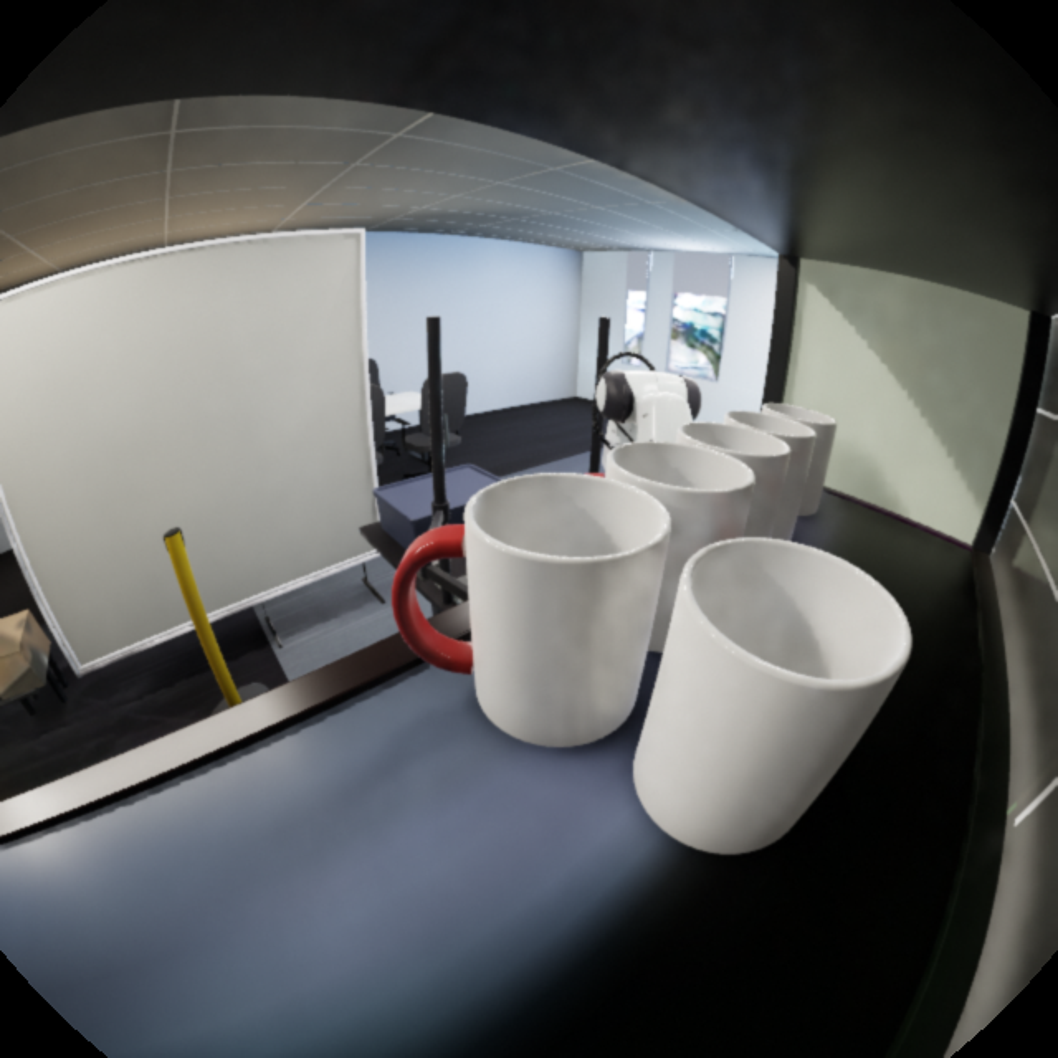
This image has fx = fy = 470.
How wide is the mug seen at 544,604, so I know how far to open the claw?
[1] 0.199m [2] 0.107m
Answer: 2
